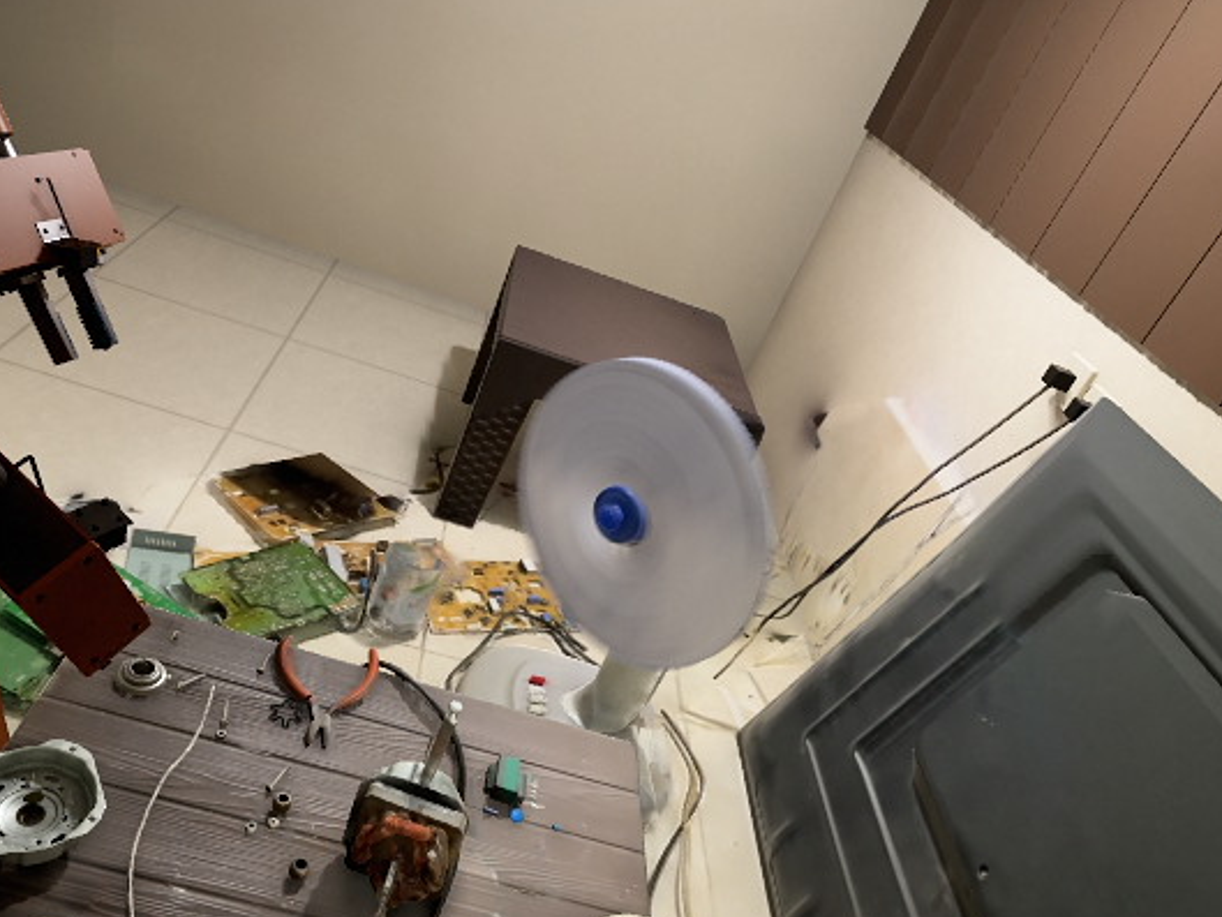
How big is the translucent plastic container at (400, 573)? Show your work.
Physical size ≈ 15.3 cm
Opposite edges: (384, 630), (421, 547)
Size in the image = sqrt((421 - 384)^2 + (630 - 547)^2) = 91 px
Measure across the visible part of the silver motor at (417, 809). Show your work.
Physical size ≈ 9.2 cm
Opposite edges: (348, 814), (464, 807)
Size in the image = sqrt((464 - 348)^2 + (814 - 807)^2) = 116 px
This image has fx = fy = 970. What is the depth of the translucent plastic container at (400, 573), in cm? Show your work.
Distance = focal length * physical size / size in the image = 970 * 15.3 / 91 = 163.1 cm
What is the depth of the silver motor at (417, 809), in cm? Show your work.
Distance = focal length * physical size / size in the image = 970 * 9.2 / 116 = 76.9 cm
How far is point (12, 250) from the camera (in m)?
0.796
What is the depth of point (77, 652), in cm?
50.9
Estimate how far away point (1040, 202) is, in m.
1.689
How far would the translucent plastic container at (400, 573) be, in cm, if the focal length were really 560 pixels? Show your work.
Distance = focal length * physical size / size in the image = 560 * 15.3 / 91 = 94.2 cm
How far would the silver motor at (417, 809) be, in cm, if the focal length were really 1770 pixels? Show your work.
Distance = focal length * physical size / size in the image = 1770 * 9.2 / 116 = 140.4 cm
